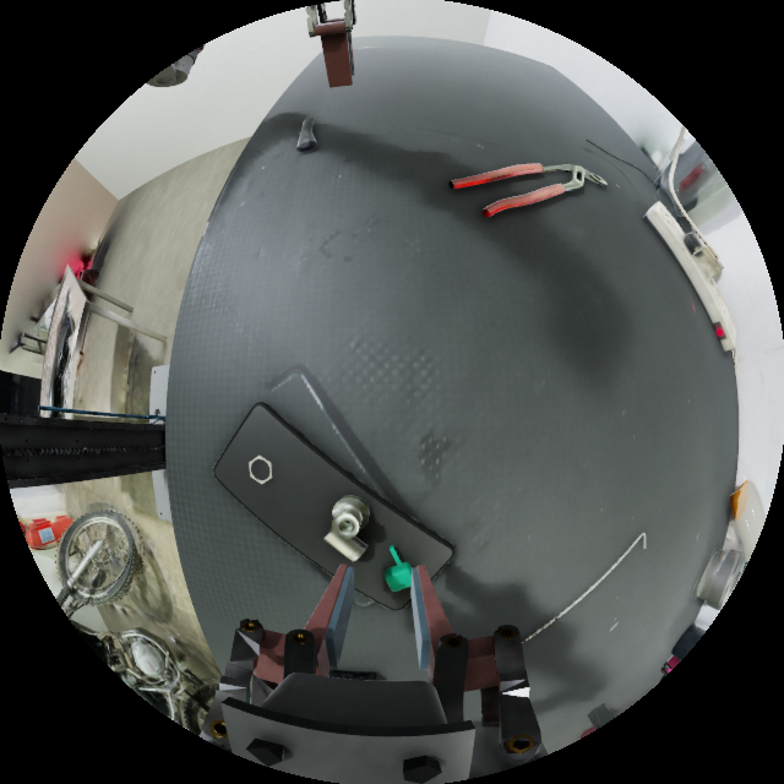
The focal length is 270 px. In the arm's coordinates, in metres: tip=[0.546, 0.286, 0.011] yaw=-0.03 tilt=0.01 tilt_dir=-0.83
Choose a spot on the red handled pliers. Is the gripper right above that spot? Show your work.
Red handled pliers: pixel (526, 200)
Spot straight below the gripper: (383, 550)
Error right in the image ≈ 0.139 m
Error up in the image ≈ 0.301 m
Image right, in the arm's axes = (cos(yaw), sin(yaw)) = (cos(-0.03), sin(-0.03)) = (1.000, -0.030)
Image up, in the arm's axes = (-sin(yaw), cos(yaw)) = (0.030, 1.000)
Move = error right × image right + error up × image up = 0.139 × (1.000, -0.030) + 0.301 × (0.030, 1.000) = (0.148, 0.297) m
New position = tip + move = (0.546, 0.286) + (0.148, 0.297) = (0.694, 0.583) m
Length of the move = √(0.148² + 0.297²) = 0.332 m
Lined up (within 0.02 m)? 0.332 ≥ 0.02, so no
